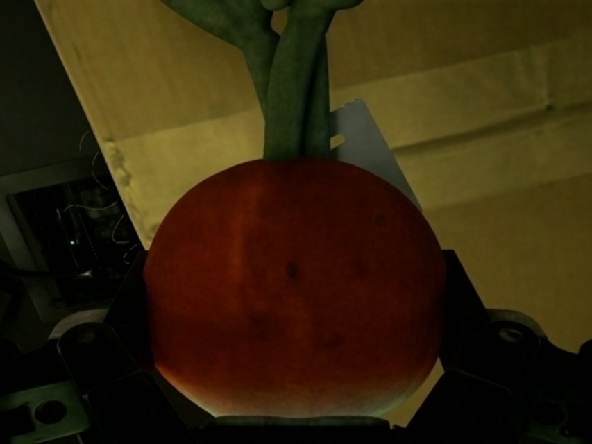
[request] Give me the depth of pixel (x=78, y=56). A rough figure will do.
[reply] Roughly 0.25 m
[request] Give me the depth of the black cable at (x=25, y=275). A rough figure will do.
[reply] Roughly 0.56 m
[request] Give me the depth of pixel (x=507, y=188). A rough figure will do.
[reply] Roughly 0.28 m
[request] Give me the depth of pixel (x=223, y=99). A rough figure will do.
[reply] Roughly 0.26 m
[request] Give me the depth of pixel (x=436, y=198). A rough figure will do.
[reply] Roughly 0.28 m
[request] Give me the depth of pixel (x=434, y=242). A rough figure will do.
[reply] Roughly 0.15 m
